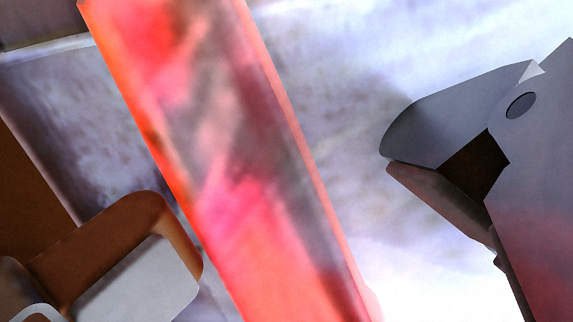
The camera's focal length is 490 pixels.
Question: i need the depth for the spot at (49, 256)
(in inches)
Answer: Maybe 4.3 inches.

Question: Which one's nearer, the spot at (86, 280) or the spot at (362, 320)?
Answer: Looks like the spot at (86, 280).

Question: So how far away from us is the spot at (267, 56) in this picture? (in inches)
Answer: Roughly 3.7 inches.

